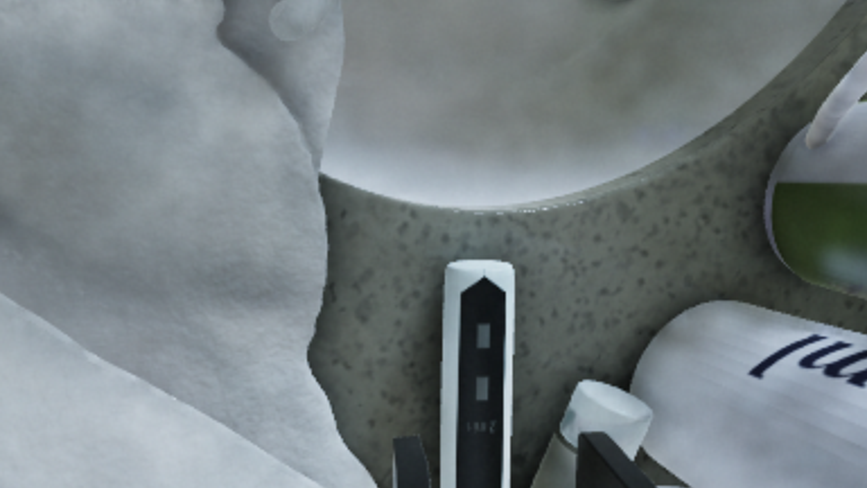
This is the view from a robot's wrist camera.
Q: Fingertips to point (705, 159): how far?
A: roughly 15.4 centimeters
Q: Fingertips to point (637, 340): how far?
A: roughly 11.4 centimeters
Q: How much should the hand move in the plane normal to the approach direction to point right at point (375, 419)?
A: left by 3.1 centimeters / down by 1.2 centimeters
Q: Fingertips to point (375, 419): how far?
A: roughly 7.3 centimeters
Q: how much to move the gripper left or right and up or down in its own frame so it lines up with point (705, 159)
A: right by 9.6 centimeters / up by 8.3 centimeters
